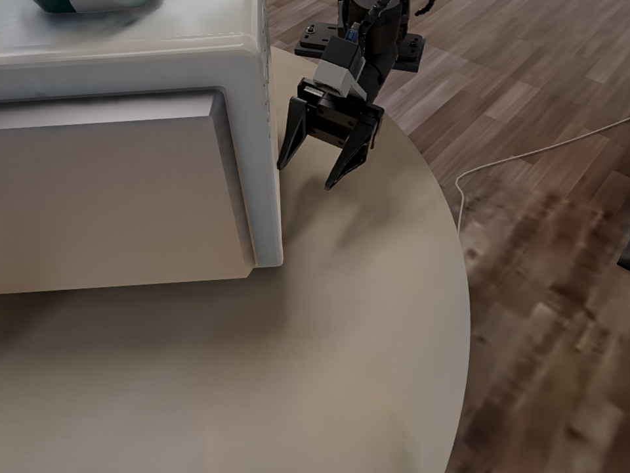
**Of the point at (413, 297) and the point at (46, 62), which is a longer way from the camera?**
That would be the point at (413, 297).

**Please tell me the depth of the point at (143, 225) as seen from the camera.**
39.7 centimeters or so.

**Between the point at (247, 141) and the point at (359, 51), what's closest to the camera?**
The point at (247, 141) sits closer.

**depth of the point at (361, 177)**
Its depth is about 61.9 centimeters.

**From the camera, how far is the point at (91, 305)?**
I'd estimate 50.2 centimeters.

